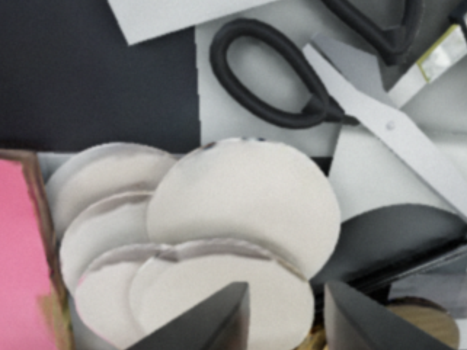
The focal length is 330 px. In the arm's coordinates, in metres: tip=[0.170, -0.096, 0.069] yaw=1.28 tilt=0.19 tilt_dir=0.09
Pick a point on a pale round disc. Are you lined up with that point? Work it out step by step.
Pale round disc: at (99, 288)
Spot straight below the gripper: (275, 181)
Error right in the image ≈ -0.074 m
Error up in the image ≈ -0.045 m
Image right, in the arm's axes = (cos(yaw), sin(yaw)) = (cos(1.28), sin(1.28)) = (0.287, 0.958)
Image up, in the arm's axes = (-sin(yaw), cos(yaw)) = (-0.958, 0.287)
Move = error right · image right + error up · image up = -0.074 · (0.287, 0.958) + (-0.045) · (-0.958, 0.287) = (0.022, -0.084) m
Target = tip + move = (0.170, -0.096) + (0.022, -0.084) = (0.192, -0.180) m
Distance to move = √(0.022² + (-0.084)²) = 0.087 m
Lined up (within 0.02 m)? 0.087 ≥ 0.02, so no
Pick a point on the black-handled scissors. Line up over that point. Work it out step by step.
Black-handled scissors: at (387, 119)
Spot straight below the gripper: (275, 181)
Error right in the image ≈ 0.045 m
Error up in the image ≈ 0.023 m
Image right, in the arm's axes = (cos(yaw), sin(yaw)) = (cos(1.28), sin(1.28)) = (0.287, 0.958)
Image up, in the arm's axes = (-sin(yaw), cos(yaw)) = (-0.958, 0.287)
Move = error right · image right + error up · image up = 0.045 · (0.287, 0.958) + 0.023 · (-0.958, 0.287) = (-0.009, 0.050) m
Target = tip + move = (0.170, -0.096) + (-0.009, 0.050) = (0.161, -0.046) m
Distance to move = √((-0.009)² + 0.050²) = 0.051 m
Lined up before moving (within 0.02 m)? 0.051 ≥ 0.02, so no
